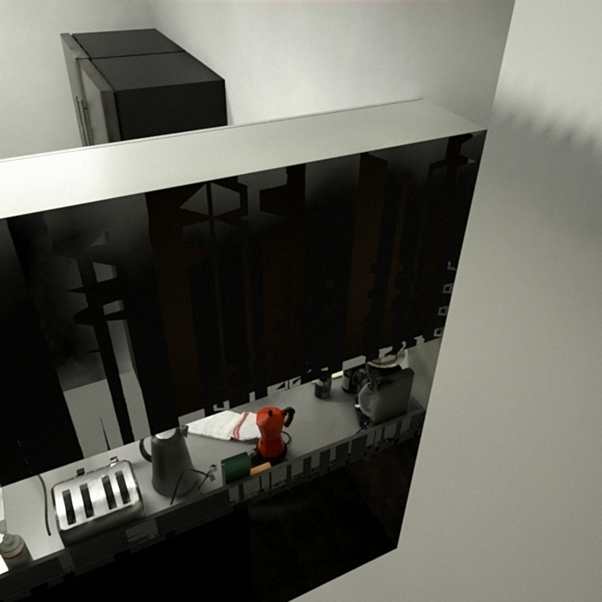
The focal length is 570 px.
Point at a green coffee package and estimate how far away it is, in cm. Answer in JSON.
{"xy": [231, 464], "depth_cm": 200.4}
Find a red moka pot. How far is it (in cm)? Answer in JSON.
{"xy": [270, 441], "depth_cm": 216.0}
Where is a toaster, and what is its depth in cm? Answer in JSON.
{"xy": [99, 489], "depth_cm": 192.6}
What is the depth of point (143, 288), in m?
1.412
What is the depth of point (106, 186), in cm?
129.6
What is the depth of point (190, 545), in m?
2.154
